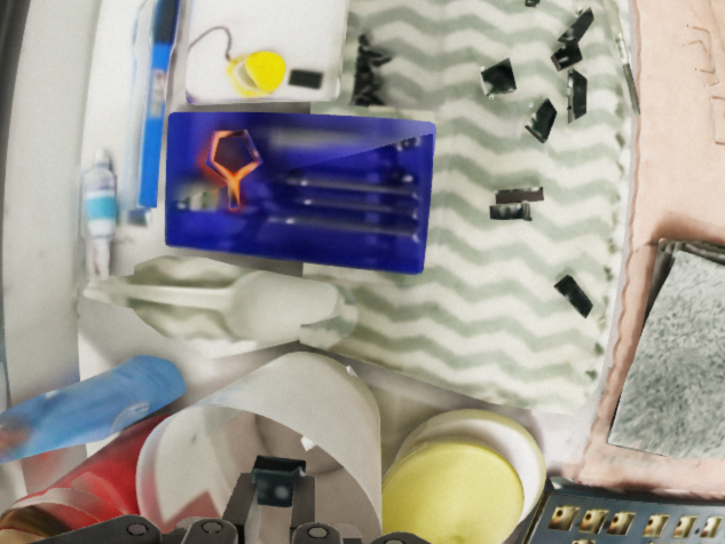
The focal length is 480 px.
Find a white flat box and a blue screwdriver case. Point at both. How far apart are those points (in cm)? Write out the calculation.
White flat box: at (231, 32), depth ≈ 21.1 cm
Blue screwdriver case: at (258, 210), depth ≈ 21.8 cm
Gap in the image plane ≈ 8.8 cm
Depth gap = 21.8 - 21.1 = 0.7 cm
Total distance = √(gap in the image plane² + depth gap²) = √(8.8² + 0.7²) = 8.8 cm
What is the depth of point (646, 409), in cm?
17.7
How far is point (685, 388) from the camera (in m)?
0.173
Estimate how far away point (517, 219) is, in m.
0.187
